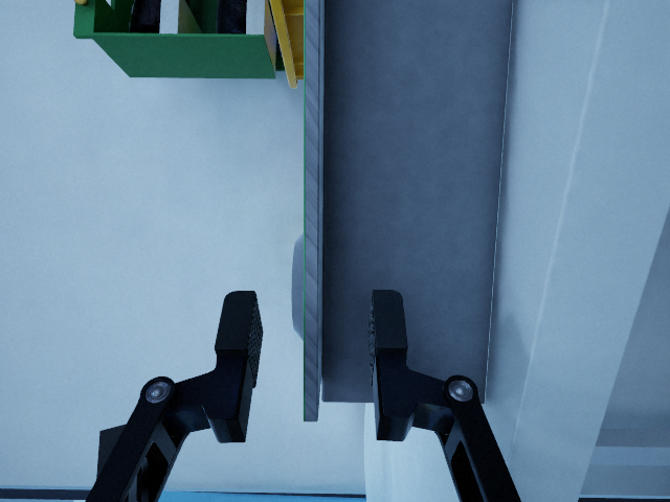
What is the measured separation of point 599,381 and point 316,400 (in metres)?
0.077

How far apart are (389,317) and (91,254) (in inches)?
27.50

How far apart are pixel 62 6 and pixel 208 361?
54.5 cm

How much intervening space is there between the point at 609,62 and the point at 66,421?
3.217 ft

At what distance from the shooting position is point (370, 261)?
14.7cm

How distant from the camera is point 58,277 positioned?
2.338ft

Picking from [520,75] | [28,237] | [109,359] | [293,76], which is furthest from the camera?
[109,359]

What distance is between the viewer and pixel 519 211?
13.0 centimetres

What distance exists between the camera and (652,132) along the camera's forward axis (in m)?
0.098

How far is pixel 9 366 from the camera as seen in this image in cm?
78.2

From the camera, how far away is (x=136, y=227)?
26.68 inches

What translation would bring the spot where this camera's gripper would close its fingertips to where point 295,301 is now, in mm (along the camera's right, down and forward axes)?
(-8, -2, 30)

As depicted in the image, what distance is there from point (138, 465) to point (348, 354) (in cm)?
7.7

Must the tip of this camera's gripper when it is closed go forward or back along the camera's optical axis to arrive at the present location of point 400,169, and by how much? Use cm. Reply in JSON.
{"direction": "forward", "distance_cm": 1.9}

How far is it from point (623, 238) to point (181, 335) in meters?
0.734

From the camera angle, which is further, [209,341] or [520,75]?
[209,341]

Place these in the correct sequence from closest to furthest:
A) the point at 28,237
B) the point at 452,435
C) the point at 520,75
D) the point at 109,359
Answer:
the point at 452,435 < the point at 520,75 < the point at 28,237 < the point at 109,359

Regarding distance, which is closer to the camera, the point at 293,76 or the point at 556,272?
the point at 556,272

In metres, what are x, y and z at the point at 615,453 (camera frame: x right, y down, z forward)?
(0.441, 0.319, 0.719)

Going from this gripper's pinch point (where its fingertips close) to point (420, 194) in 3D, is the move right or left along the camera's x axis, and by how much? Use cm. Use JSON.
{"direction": "right", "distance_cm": 3.2}

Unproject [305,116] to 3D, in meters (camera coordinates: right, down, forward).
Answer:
(-0.007, -0.033, 0.113)

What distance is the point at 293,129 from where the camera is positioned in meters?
0.618

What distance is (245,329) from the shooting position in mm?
110

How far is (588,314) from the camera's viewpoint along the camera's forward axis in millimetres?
116

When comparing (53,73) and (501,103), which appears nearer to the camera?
(501,103)

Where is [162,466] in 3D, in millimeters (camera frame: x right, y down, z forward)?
(-39, 48, 102)

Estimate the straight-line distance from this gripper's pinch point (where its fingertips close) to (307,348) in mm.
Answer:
7
